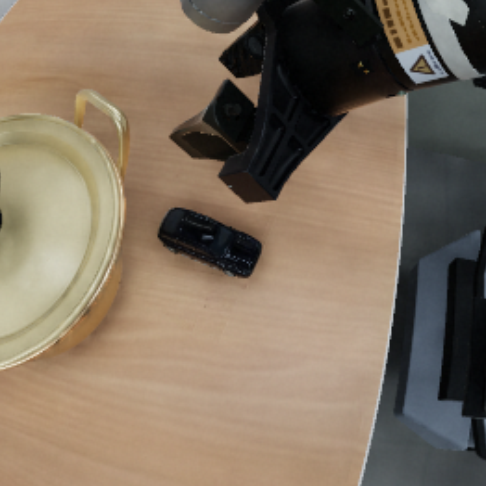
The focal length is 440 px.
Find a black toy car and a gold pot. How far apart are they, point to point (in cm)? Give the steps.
Black toy car: pixel (232, 245), depth ~ 27.8 cm
Gold pot: pixel (91, 319), depth ~ 25.6 cm
Difference in the image plane ~ 9.6 cm
Depth difference = 27.8 - 25.6 = 2.2 cm
Distance = sqrt(difference in the image plane**2 + depth difference**2) = sqrt(9.6**2 + 2.2**2) = 9.8 cm
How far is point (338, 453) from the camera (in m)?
0.228
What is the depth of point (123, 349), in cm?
27.0
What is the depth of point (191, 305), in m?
0.279
